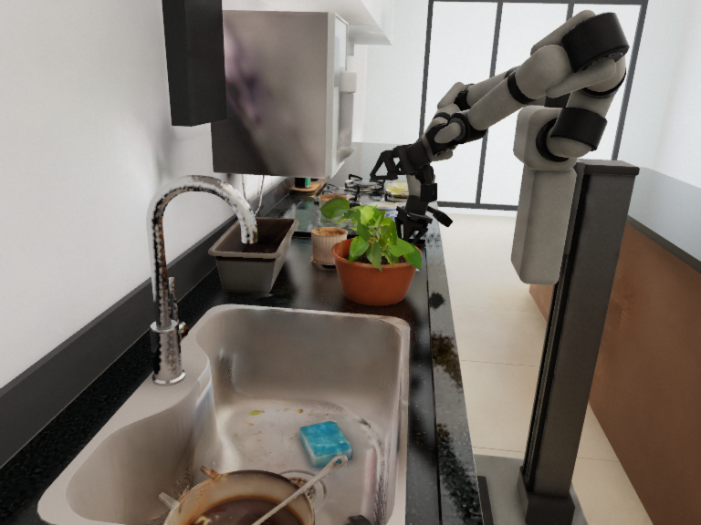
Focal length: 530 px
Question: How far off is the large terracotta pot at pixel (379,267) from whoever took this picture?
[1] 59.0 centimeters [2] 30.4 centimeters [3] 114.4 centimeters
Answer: 3

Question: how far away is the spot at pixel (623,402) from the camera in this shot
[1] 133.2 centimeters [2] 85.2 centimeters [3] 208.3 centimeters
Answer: 3

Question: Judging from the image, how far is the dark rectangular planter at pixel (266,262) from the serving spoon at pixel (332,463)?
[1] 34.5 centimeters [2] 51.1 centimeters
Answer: 2

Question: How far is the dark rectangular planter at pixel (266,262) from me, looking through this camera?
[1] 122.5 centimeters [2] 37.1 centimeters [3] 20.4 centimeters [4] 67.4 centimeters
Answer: 1

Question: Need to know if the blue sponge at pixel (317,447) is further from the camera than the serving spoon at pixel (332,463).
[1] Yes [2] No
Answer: 1

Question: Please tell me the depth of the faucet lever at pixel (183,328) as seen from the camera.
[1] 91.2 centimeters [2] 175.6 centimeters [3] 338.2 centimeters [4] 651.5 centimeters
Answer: 1

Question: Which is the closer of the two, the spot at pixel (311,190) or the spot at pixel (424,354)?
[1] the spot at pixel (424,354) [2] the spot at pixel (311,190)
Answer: 1

